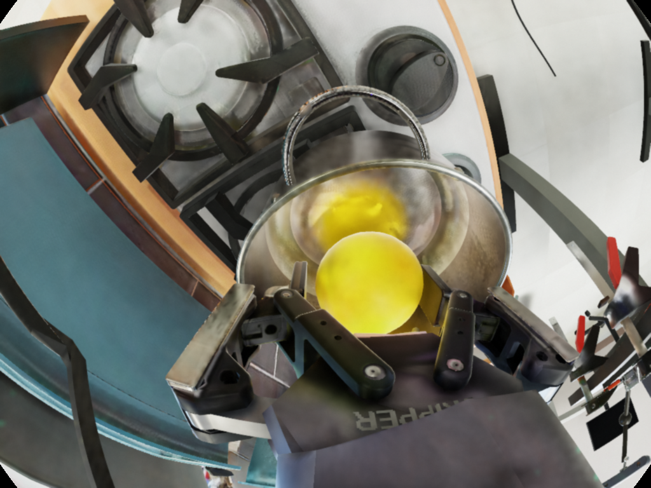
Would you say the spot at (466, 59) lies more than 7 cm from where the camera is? yes
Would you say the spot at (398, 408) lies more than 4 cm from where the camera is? yes
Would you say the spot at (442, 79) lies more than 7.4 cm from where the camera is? yes
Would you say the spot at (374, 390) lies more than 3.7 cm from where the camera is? yes
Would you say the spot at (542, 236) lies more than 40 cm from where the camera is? yes
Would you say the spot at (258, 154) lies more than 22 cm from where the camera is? no
